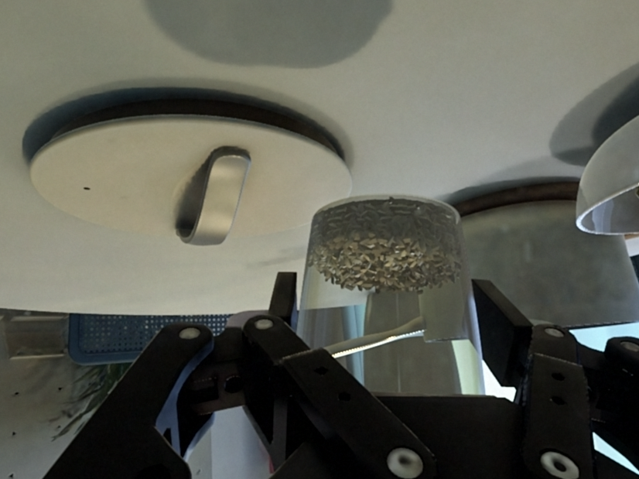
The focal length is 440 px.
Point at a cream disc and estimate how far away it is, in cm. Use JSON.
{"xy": [148, 158], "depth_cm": 23.9}
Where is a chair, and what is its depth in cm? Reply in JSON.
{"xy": [73, 340], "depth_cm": 111.9}
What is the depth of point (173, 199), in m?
0.295
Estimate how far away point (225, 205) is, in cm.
26.5
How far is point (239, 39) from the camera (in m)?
0.183
